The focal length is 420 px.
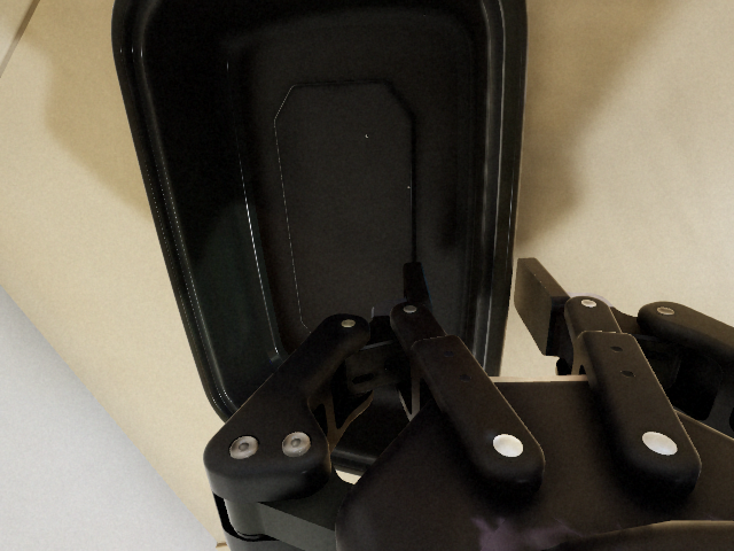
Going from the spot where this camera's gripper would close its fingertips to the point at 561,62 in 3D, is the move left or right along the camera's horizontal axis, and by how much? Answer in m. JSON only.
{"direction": "right", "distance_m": 0.028}

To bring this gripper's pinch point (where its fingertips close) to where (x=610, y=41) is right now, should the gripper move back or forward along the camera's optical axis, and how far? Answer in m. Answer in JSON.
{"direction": "back", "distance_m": 0.029}

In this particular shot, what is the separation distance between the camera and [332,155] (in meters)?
0.19

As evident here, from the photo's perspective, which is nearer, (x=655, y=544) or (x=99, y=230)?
(x=655, y=544)

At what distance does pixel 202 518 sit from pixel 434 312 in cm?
31.9

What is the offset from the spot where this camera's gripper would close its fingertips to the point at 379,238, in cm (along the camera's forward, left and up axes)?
(2.7, 3.5, 1.9)

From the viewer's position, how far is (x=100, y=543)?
1.054 ft

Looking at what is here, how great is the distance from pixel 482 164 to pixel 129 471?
0.38 m

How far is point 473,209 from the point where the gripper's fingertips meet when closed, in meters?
0.03

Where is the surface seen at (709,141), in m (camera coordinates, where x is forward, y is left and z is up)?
(0.144, -0.117, 0.045)

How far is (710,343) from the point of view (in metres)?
0.10

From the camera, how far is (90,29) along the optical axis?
207 mm

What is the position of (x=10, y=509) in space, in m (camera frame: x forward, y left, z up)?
(0.289, 0.243, -0.159)

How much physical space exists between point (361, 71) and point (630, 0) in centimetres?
9.4

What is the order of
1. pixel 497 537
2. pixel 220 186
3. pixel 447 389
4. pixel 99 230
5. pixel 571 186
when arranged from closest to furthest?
pixel 497 537
pixel 447 389
pixel 571 186
pixel 220 186
pixel 99 230

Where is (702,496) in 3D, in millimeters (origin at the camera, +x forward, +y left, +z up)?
(68, -54, -35)

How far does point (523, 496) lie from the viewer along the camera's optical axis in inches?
2.68

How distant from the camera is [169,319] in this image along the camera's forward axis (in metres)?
0.28

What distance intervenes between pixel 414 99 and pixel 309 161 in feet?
0.18

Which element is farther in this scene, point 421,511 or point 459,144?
point 459,144

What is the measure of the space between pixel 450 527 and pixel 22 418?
368 millimetres

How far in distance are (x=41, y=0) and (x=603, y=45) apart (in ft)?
0.84

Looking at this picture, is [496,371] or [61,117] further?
[61,117]

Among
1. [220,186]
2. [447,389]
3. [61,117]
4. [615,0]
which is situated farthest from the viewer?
[61,117]

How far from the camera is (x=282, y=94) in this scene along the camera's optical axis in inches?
7.34

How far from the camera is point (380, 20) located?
161mm

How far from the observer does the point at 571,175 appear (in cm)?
16.3
